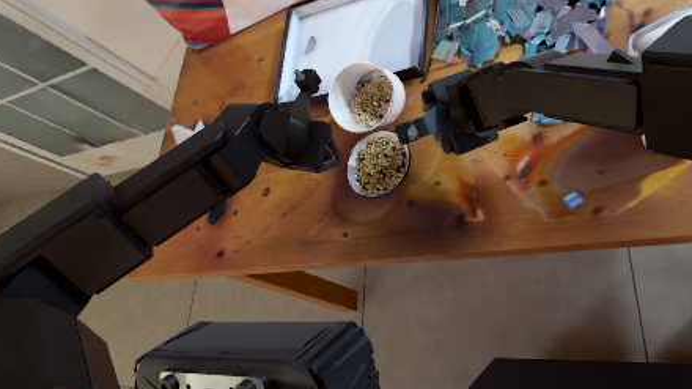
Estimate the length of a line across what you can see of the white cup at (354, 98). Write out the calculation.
Physical span ~ 13.0 cm
Edge pixels: (329, 107), (401, 83)
Span in the image = sqrt((401 - 329)**2 + (107 - 83)**2) = 76 px
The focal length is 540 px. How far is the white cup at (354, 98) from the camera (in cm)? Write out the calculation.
Depth = focal length * physical span / span in the image = 540 * 13.0 / 76 = 92.4 cm
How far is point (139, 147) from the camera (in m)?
2.35
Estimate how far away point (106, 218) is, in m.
0.58
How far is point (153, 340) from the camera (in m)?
2.06
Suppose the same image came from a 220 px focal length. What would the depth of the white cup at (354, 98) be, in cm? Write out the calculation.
Depth = focal length * physical span / span in the image = 220 * 13.0 / 76 = 37.6 cm
